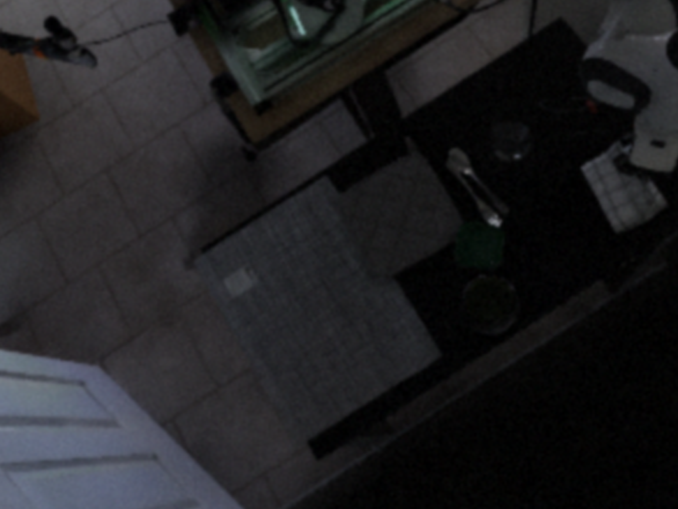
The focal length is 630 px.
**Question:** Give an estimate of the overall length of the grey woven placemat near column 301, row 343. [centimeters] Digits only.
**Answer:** 45

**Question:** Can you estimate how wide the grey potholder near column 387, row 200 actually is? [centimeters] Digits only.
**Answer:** 21

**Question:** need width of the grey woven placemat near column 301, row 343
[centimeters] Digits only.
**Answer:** 30

